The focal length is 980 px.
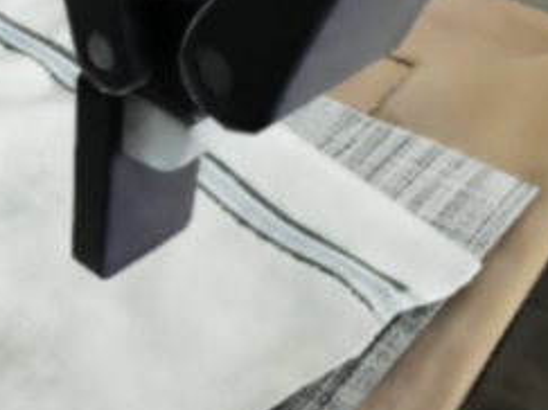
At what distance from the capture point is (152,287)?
12.24 inches

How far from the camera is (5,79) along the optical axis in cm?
37.7

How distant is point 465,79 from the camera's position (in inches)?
17.31

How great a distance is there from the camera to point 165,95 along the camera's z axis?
128 millimetres

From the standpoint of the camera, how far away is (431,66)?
1.456ft

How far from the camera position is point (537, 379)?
1174mm

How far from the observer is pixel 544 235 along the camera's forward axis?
1.234 ft

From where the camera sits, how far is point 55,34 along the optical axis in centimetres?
41.0

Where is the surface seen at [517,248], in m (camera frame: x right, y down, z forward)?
(0.082, 0.016, 0.364)

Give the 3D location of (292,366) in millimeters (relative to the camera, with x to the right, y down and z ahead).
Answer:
(5, 47, 287)

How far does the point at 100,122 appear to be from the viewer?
0.14 m
